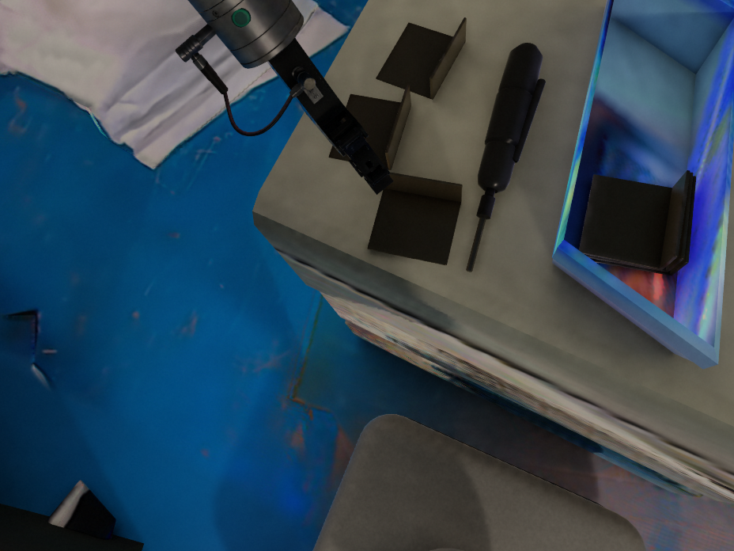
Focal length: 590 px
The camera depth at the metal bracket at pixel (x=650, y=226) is 55.3 centimeters.
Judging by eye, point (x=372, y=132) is 62.9 centimeters from the camera.
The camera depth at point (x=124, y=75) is 164.3 centimeters.
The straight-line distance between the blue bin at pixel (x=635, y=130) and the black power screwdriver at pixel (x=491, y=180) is 15.2 centimeters.
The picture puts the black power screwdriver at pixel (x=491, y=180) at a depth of 56.9 centimeters.
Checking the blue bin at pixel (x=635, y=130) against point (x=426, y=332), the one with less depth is the blue bin at pixel (x=635, y=130).
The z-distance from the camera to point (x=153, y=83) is 163.4 centimeters.
